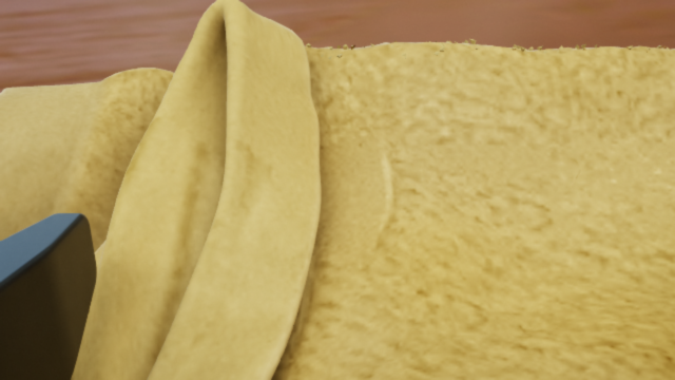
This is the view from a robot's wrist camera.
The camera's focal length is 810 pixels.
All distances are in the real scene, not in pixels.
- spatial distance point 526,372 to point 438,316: 1.7 cm
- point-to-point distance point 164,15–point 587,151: 12.1 cm
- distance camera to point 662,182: 13.8 cm
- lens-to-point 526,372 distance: 11.1 cm
